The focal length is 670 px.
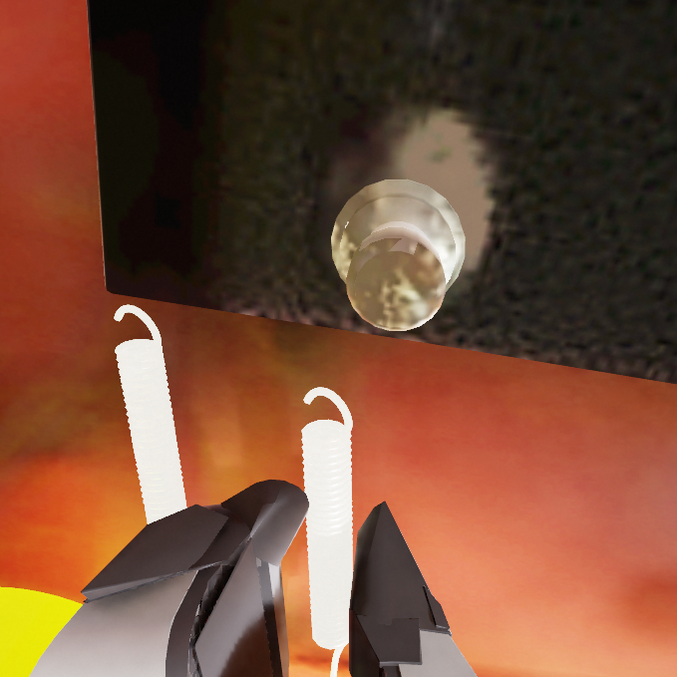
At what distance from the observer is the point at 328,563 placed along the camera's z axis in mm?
118

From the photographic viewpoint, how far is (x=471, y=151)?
81 mm

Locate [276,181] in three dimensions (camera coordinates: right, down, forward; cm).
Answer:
(-0.8, -2.0, 8.6)

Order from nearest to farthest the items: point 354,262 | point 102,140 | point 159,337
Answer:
point 354,262, point 102,140, point 159,337

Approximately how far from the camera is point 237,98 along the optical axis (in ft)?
0.268

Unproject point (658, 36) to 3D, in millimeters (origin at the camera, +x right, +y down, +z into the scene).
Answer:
(35, -33, 72)

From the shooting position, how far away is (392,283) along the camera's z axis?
0.212ft

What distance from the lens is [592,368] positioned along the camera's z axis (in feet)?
0.307

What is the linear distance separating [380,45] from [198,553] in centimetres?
6.5

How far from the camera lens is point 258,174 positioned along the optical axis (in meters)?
0.086

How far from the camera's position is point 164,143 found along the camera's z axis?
86 mm

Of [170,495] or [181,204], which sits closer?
[181,204]

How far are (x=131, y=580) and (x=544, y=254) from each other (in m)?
0.065

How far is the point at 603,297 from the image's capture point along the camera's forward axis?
0.289 feet

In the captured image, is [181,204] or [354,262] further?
[181,204]

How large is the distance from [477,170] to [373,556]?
0.208 ft

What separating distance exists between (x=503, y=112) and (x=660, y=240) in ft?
0.086

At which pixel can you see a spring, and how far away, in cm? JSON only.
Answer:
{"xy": [325, 535], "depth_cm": 11.5}
